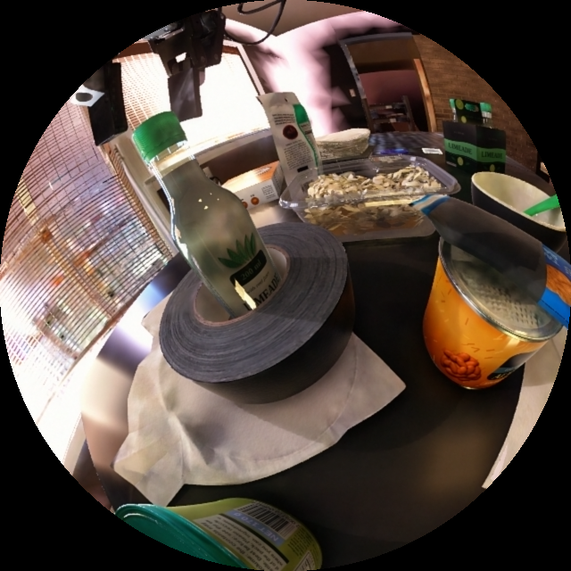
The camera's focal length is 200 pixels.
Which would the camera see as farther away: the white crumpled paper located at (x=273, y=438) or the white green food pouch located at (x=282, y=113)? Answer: The white green food pouch
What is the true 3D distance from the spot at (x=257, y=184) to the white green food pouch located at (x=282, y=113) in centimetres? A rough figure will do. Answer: Around 16 cm
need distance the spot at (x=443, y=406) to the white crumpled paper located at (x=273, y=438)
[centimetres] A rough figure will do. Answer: Around 10 cm
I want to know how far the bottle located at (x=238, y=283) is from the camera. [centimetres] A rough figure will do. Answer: Around 11 cm
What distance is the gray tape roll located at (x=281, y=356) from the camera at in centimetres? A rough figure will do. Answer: Around 8 cm
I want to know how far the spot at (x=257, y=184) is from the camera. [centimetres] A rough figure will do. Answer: Around 37 cm
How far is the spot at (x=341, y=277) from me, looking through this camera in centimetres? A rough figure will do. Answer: Around 11 cm
